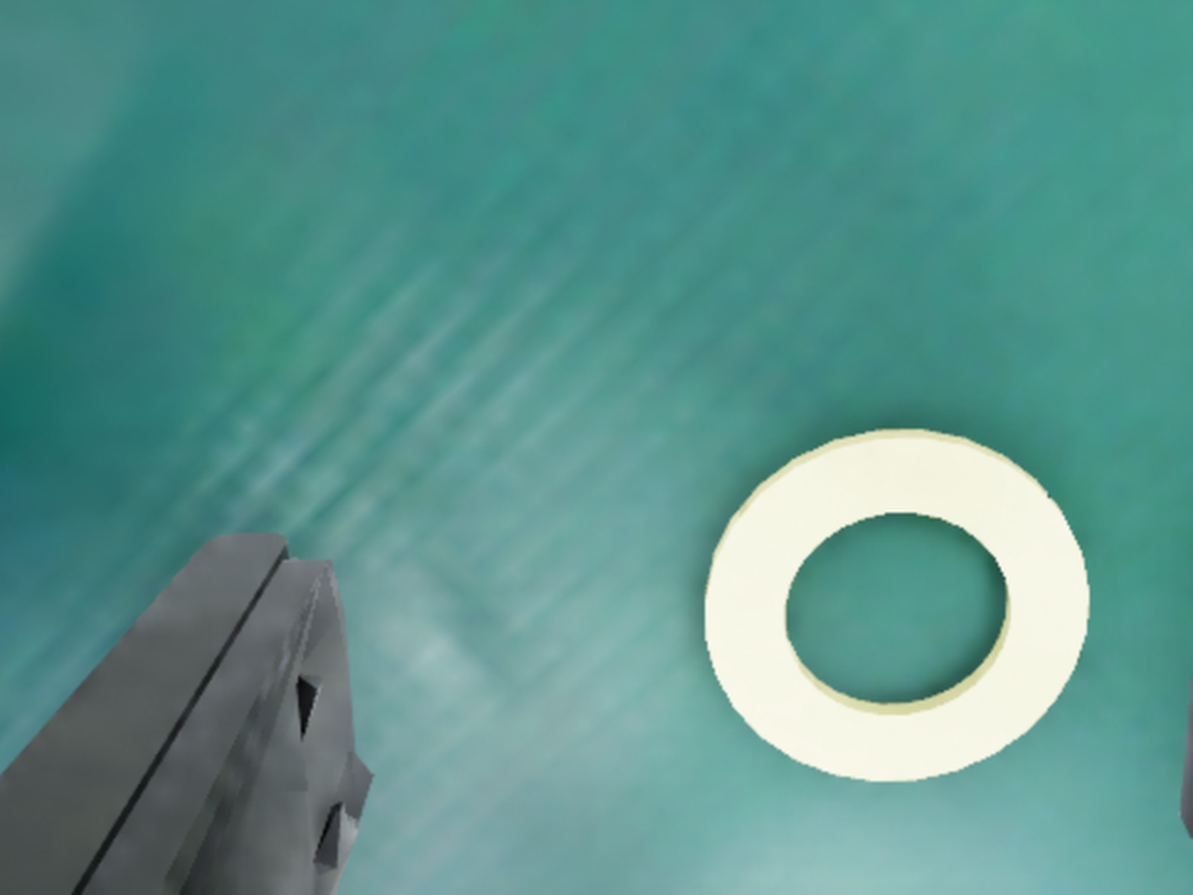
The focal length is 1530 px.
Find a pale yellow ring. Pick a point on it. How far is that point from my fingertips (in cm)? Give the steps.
Where the fingertips would meet: at (790, 678), depth ≈ 7.3 cm
Pale yellow ring: at (994, 721), depth ≈ 9.6 cm
Forward = object depth − fingertip depth = 9.6 − 7.3 = 2.3 cm
Right of the fingertips ≈ 1.3 cm
Down from the fingertips ≈ 0.7 cm
Total distance = √(forward² + right² + down²) = √(2.3² + 1.3² + 0.7²) = 2.7 cm
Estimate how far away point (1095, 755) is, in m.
0.10
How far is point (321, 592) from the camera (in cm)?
6.8
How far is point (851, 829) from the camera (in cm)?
10.1
